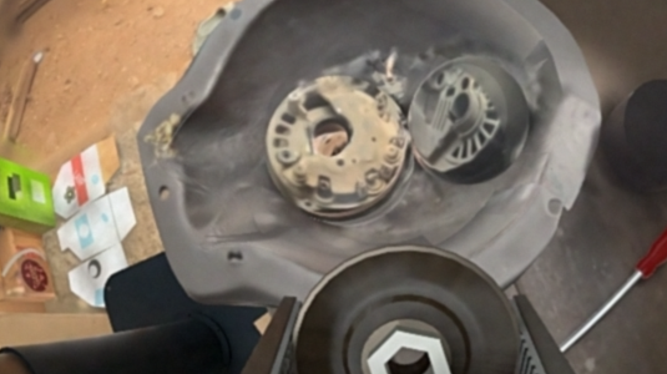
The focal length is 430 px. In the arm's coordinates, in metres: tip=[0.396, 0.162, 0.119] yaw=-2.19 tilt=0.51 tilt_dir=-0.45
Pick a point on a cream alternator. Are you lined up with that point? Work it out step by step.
Cream alternator: pixel (349, 172)
Spot straight below the gripper: (416, 289)
Gap right in the picture ≈ -0.050 m
Gap up in the picture ≈ 0.084 m
Picture right, in the arm's axes = (cos(yaw), sin(yaw)) = (cos(-2.19), sin(-2.19)) = (-0.580, -0.814)
Picture up, in the arm's axes = (-sin(yaw), cos(yaw)) = (0.814, -0.580)
Move = gap right × picture right + gap up × picture up = -0.050 × (-0.580, -0.814) + 0.084 × (0.814, -0.580) = (0.097, -0.008) m
New position = tip + move = (0.396, 0.162) + (0.097, -0.008) = (0.493, 0.154) m
Distance to move = √(0.097² + (-0.008)²) = 0.097 m
Lined up (within 0.02 m)? 0.097 ≥ 0.02, so no
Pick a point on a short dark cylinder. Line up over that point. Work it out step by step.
Short dark cylinder: pixel (650, 120)
Spot straight below the gripper: (416, 289)
Gap right in the picture ≈ 0.246 m
Gap up in the picture ≈ 0.147 m
Picture right, in the arm's axes = (cos(yaw), sin(yaw)) = (cos(-2.19), sin(-2.19)) = (-0.580, -0.814)
Picture up, in the arm's axes = (-sin(yaw), cos(yaw)) = (0.814, -0.580)
Move = gap right × picture right + gap up × picture up = 0.246 × (-0.580, -0.814) + 0.147 × (0.814, -0.580) = (-0.023, -0.286) m
New position = tip + move = (0.396, 0.162) + (-0.023, -0.286) = (0.373, -0.124) m
Distance to move = √((-0.023)² + (-0.286)²) = 0.287 m
Lined up to begin with (within 0.02 m)? 0.287 ≥ 0.02, so no
